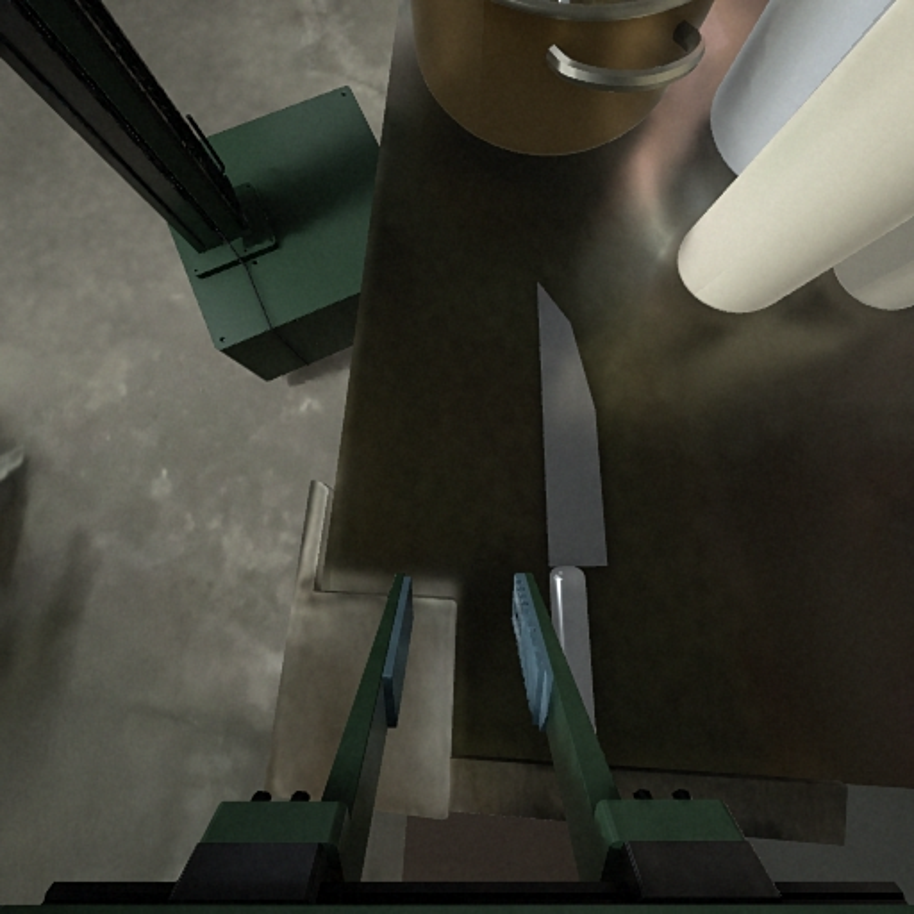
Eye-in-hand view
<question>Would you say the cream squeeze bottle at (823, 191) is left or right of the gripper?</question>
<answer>Right, no doubt.</answer>
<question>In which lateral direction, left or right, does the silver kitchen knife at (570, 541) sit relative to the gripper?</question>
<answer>That's right.</answer>
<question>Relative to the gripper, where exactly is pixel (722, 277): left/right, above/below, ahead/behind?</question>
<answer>156 mm to the right, 138 mm up and 111 mm forward.</answer>
